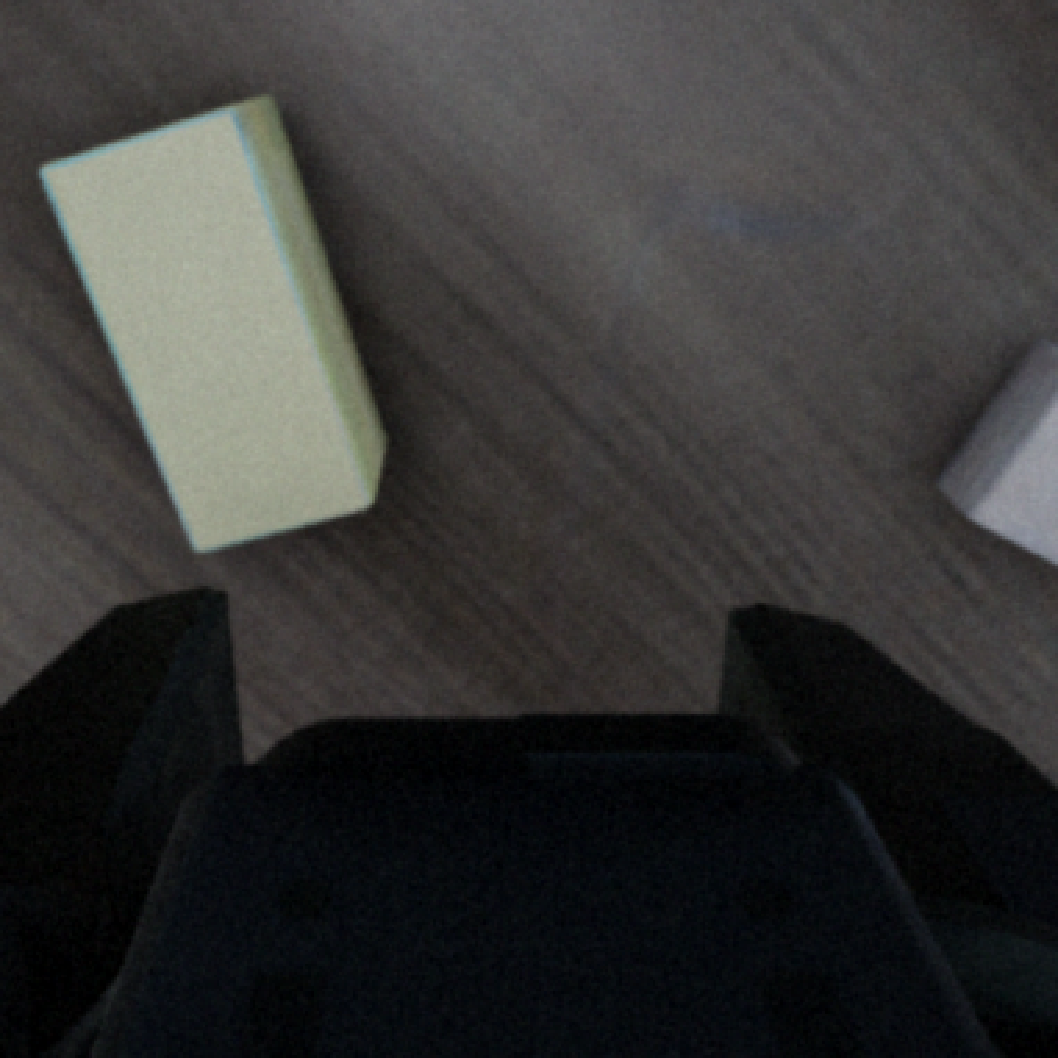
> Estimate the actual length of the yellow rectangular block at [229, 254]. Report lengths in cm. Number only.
5.9
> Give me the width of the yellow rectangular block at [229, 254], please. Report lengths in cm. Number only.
3.6
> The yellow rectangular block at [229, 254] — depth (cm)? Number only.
15.1
